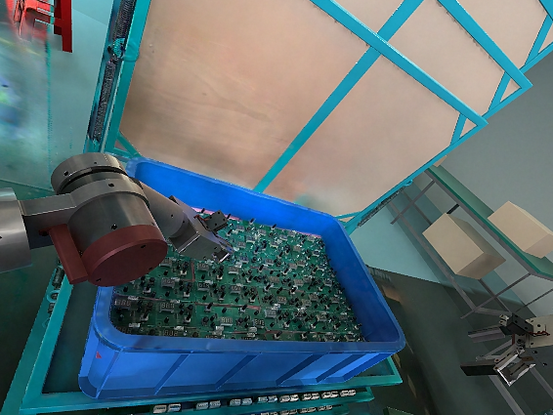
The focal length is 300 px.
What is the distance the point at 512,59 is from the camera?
2.416ft

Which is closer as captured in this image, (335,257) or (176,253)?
(176,253)

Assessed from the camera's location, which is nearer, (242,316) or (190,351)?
(190,351)

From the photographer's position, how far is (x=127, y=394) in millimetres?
472

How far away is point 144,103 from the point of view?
644mm

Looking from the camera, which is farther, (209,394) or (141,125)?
(141,125)

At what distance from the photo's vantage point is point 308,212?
0.86 metres

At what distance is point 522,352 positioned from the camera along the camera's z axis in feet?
1.63

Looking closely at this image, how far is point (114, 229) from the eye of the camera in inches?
8.96

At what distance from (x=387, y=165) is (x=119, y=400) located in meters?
0.85

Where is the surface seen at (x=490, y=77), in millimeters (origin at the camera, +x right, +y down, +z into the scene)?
(510, -309, 715)

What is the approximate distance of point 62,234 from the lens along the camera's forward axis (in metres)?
0.23

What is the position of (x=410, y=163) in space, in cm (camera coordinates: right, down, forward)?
(40.8, -13.3, 90.4)

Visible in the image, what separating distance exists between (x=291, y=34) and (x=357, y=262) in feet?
1.84

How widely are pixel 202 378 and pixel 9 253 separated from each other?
16.56 inches

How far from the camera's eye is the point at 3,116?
5.290ft

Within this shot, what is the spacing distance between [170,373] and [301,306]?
31.8 cm
